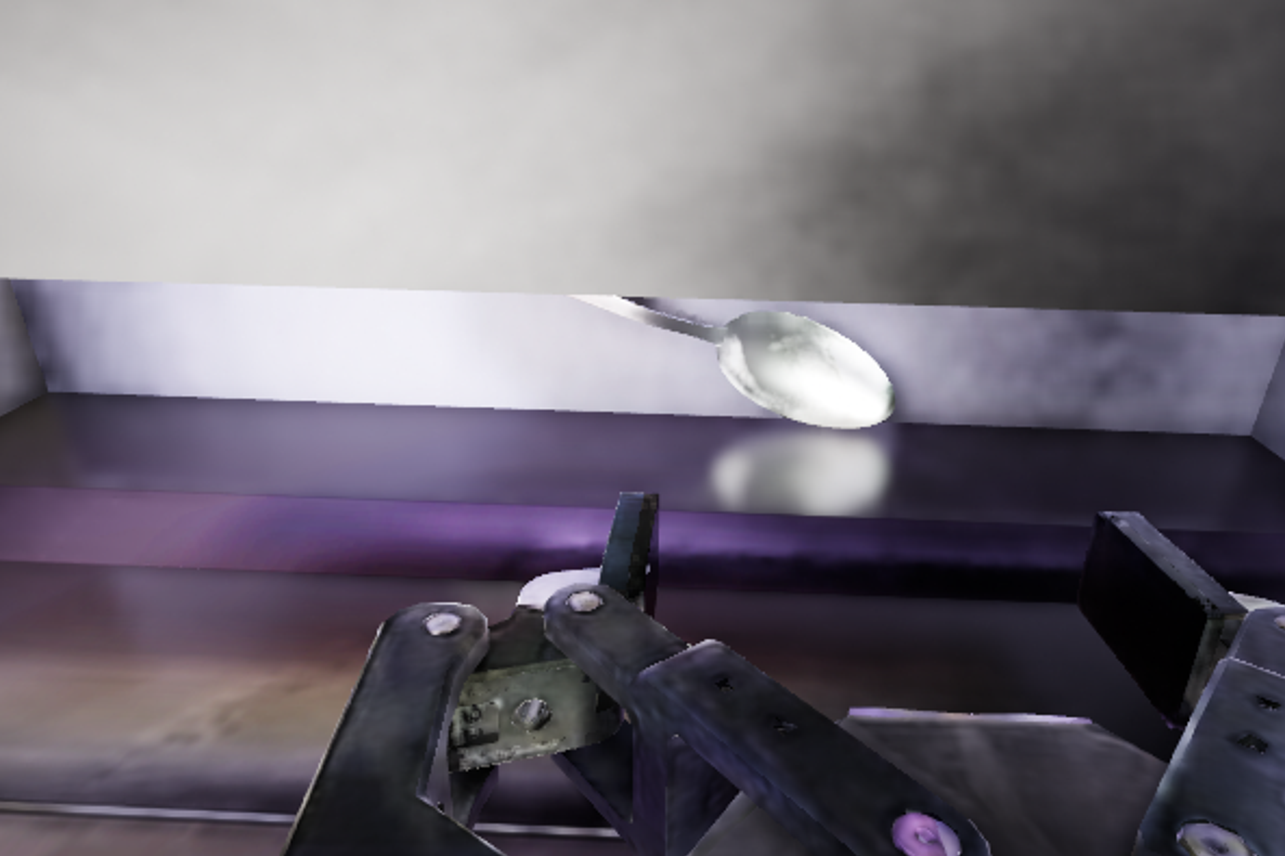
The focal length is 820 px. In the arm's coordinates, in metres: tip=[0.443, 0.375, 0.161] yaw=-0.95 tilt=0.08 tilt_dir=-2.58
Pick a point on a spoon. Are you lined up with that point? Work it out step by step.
Spoon: at (841, 395)
Where the gripper would land: (806, 345)
Offset right in the image ≈ 0.013 m
Offset up in the image ≈ -0.017 m
Image right, in the arm's axes = (cos(yaw), sin(yaw)) = (cos(-0.95), sin(-0.95)) = (0.582, -0.813)
Image up, in the arm's axes = (-sin(yaw), cos(yaw)) = (0.813, 0.582)
Move = offset right · image right + offset up · image up = 0.013 · (0.582, -0.813) + (-0.017) · (0.813, 0.582) = (-0.006, -0.020) m
Target = tip + move = (0.443, 0.375) + (-0.006, -0.020) = (0.437, 0.355) m
Length of the move = √((-0.006)² + (-0.020)²) = 0.021 m
Lined up (within 0.02 m)? 0.021 ≥ 0.02, so no
